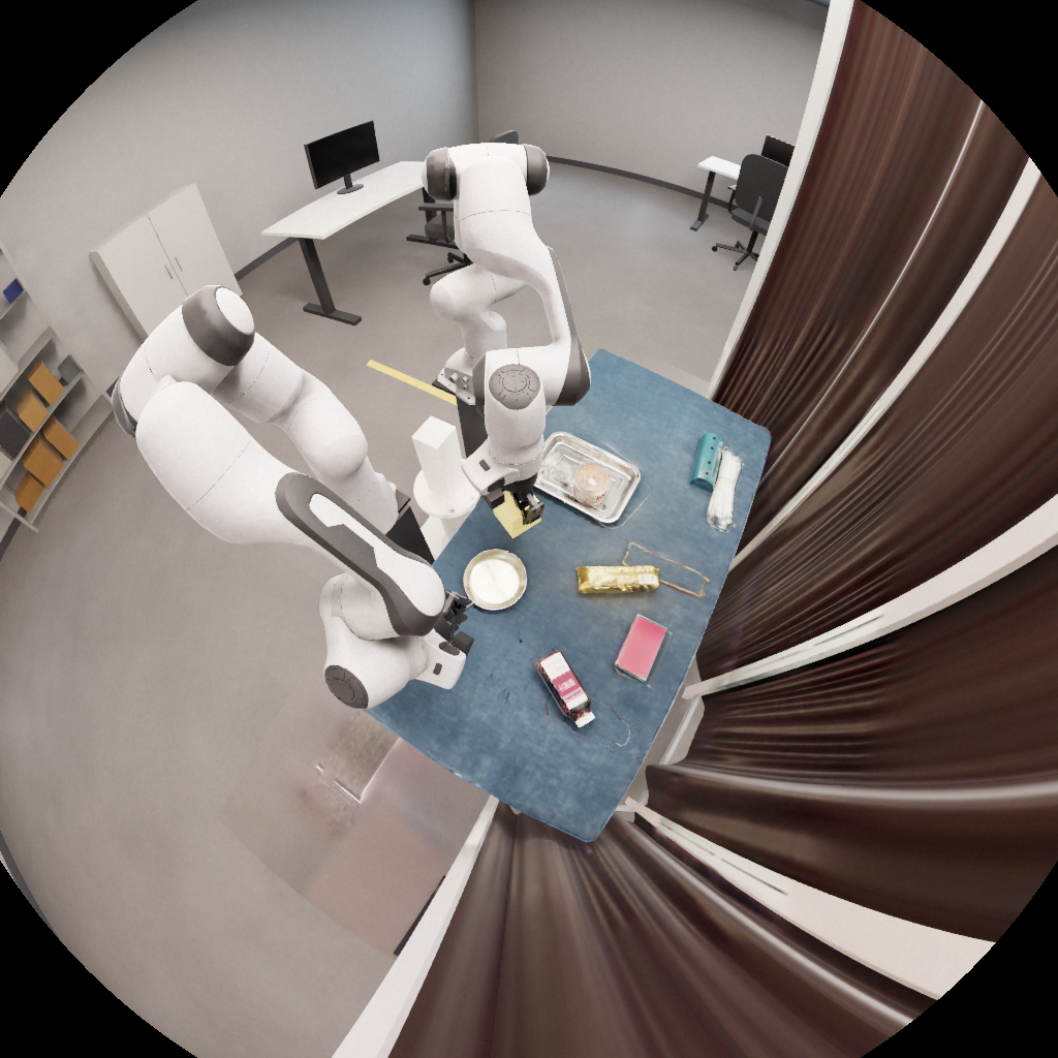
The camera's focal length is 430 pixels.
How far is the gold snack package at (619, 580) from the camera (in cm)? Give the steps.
Actual span ≈ 17.0 cm
Opposite edges: (578, 580), (658, 580)
Span in the image = 658 - 578 = 80 px
Distance from the camera = focal length × actual span / span in the image = 430 × 17.0 / 80 = 91.4 cm
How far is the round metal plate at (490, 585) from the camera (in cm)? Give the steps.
Actual span ≈ 13.5 cm
Opposite edges: (462, 579), (526, 579)
Span in the image = 526 - 462 = 64 px
Distance from the camera = focal length × actual span / span in the image = 430 × 13.5 / 64 = 90.7 cm
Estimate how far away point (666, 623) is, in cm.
87.1
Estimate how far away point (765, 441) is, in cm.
111.1
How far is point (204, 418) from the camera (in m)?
0.323
